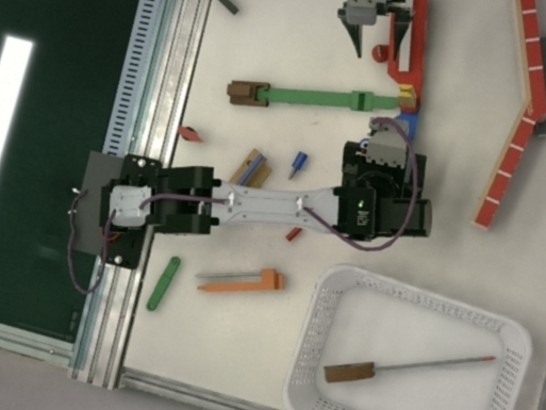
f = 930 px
the brown slotted block at (236, 91) depth (from camera): 1.60m
depth reading for the white plastic basket at (373, 312): 1.56m
range the brown slotted block at (236, 91) to the white plastic basket at (373, 312): 0.44m
the stepped wooden block at (253, 181) to the surface at (450, 203) dist: 0.34m
